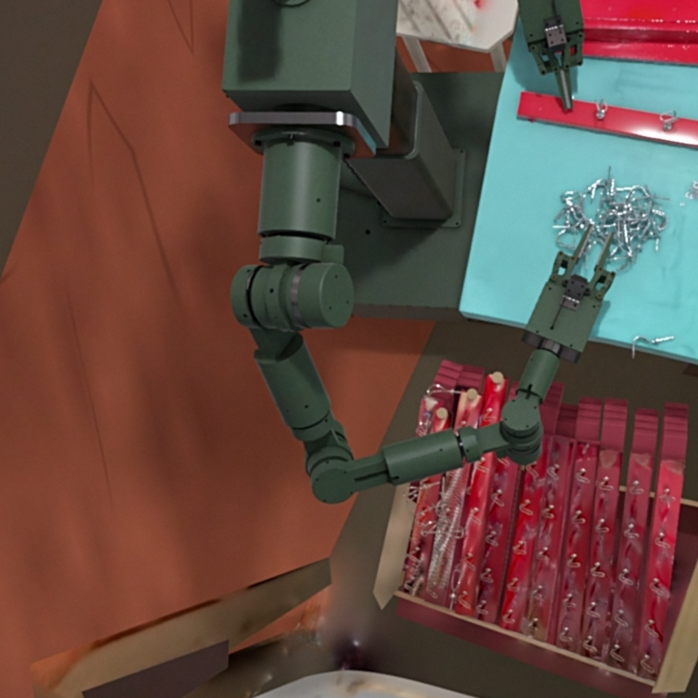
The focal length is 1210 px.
- From this vantage point, how far off is the spot at pixel x=477, y=445? No need to be exact. Don't use digits.
- six feet
- From this vantage point, how far off is the spot at pixel x=441, y=503? No need to be exact. Don't use digits.
- seven feet
- From this vantage point, how far off is the red hook strip located at x=445, y=517? No need to be exact. Don't use digits.
- seven feet
- From this vantage point, how far off is the spot at pixel x=166, y=627? No need to be exact. Don't use digits.
- nine feet
- From this vantage point, how far off is the spot at pixel x=462, y=211? No need to be exact. Don't use digits.
- nine feet
